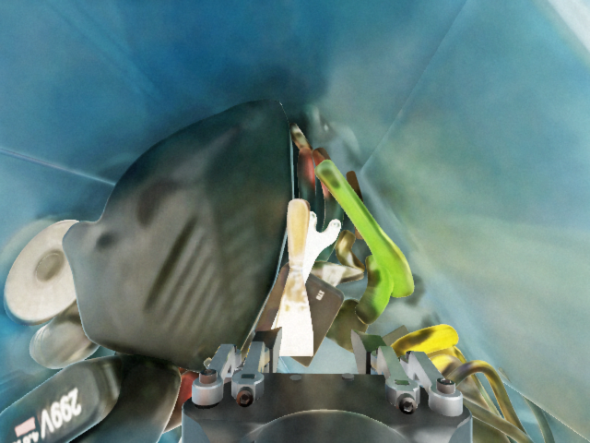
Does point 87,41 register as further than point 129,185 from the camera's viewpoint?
No

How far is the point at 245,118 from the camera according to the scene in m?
0.321

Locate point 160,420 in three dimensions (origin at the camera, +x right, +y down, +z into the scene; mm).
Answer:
(-128, 189, 325)

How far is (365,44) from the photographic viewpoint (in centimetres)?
24.8

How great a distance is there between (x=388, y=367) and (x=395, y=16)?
188 mm

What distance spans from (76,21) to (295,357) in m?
0.388

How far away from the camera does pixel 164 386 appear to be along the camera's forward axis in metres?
0.313

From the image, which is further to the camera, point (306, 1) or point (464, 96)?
point (306, 1)

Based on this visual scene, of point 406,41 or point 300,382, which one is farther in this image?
point 406,41

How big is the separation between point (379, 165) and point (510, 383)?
0.268 meters

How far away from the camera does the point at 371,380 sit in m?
0.129

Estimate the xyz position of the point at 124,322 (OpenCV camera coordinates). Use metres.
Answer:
(-0.149, 0.088, 0.299)

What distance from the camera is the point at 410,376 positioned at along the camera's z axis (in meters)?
0.144

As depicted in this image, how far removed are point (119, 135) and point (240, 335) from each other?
24.8cm

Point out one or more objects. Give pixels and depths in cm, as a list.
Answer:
- black ribbed shell [210,185]: 29.3 cm
- steel pin spanner [333,230]: 40.9 cm
- putty knife [299,221]: 39.8 cm

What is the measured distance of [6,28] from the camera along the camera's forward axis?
0.187m

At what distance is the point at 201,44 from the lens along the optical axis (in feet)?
0.919

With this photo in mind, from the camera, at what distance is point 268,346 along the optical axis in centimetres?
16.9
